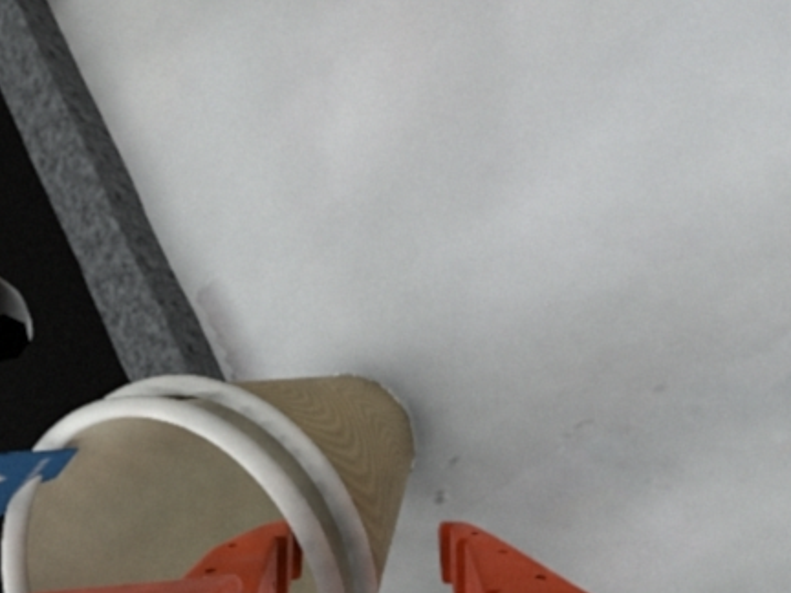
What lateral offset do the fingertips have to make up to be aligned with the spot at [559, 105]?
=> 61 millimeters right.
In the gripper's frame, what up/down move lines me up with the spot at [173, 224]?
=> 102 millimeters up.
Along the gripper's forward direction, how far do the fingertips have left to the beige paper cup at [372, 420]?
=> Roughly 25 millimeters.
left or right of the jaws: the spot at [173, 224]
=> Left.
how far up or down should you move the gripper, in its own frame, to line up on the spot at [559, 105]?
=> 127 millimeters up.
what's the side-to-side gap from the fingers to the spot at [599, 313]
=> 75 millimeters right.
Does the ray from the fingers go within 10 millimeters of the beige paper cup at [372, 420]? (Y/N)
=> N.
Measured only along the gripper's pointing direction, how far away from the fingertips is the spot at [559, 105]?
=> Roughly 36 millimeters.
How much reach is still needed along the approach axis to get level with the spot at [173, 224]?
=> Roughly 88 millimeters.
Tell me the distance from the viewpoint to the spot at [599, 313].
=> Roughly 144 millimeters.
